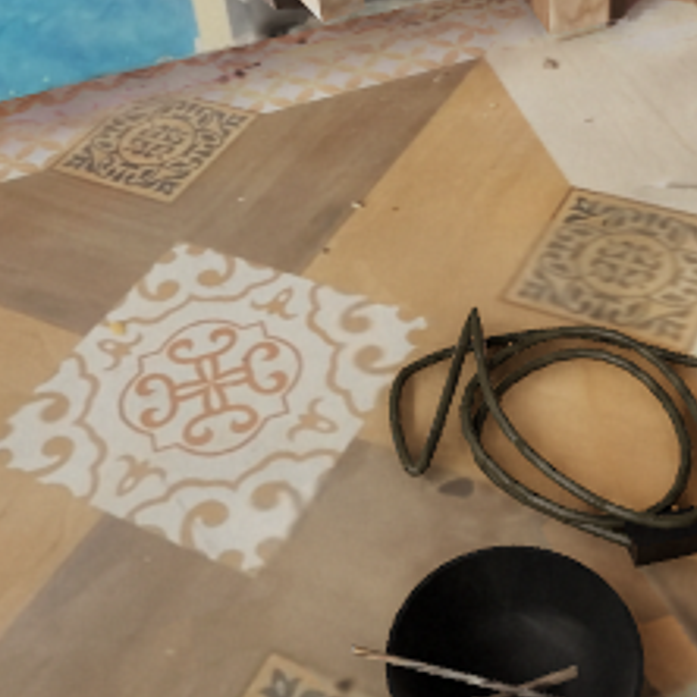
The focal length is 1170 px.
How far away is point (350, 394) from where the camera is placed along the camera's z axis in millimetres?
639

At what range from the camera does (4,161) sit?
0.842 meters

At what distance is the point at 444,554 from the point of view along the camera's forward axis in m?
0.561

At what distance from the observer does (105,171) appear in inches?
32.15

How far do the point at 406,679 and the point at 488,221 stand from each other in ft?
1.053

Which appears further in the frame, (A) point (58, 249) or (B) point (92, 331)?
(A) point (58, 249)

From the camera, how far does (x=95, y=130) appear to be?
85.4 cm

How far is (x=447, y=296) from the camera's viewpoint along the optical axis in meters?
0.680

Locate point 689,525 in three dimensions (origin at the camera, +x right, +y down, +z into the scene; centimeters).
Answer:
(15.5, 8.0, 53.5)

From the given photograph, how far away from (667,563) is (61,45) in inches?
19.70

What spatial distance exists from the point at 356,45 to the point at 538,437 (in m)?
0.409

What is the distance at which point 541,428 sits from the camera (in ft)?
1.980

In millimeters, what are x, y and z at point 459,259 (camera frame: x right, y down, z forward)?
(67, -55, 701)

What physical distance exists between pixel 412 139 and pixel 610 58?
0.163 metres

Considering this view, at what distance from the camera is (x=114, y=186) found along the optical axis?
2.631 feet
